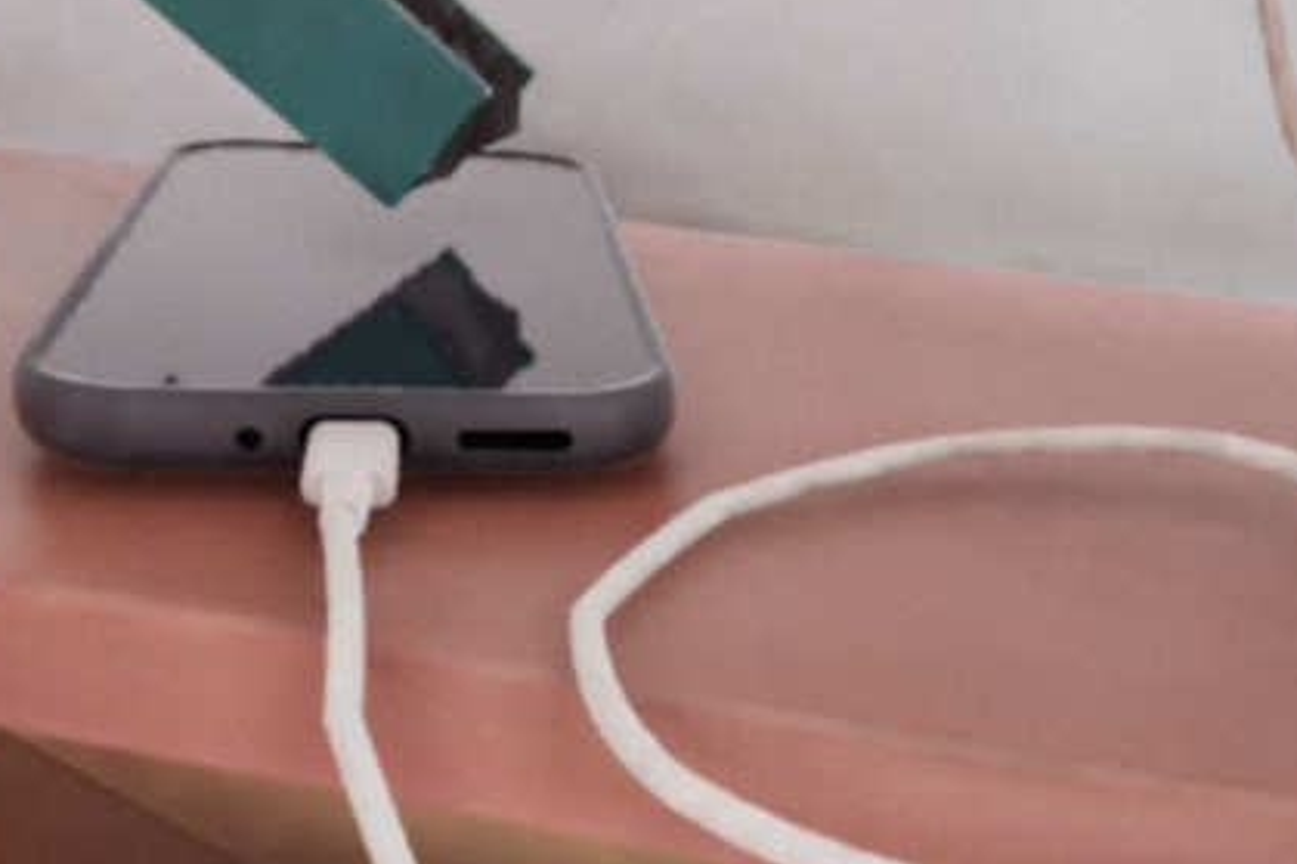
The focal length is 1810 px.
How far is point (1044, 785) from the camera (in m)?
0.17
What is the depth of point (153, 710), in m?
0.19
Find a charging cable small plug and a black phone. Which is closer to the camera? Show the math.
Charging cable small plug: pixel (332, 447), depth ≈ 20.7 cm
Black phone: pixel (533, 336), depth ≈ 24.9 cm
Comparison: 20.7 < 24.9
Closer: charging cable small plug
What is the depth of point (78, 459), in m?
0.21
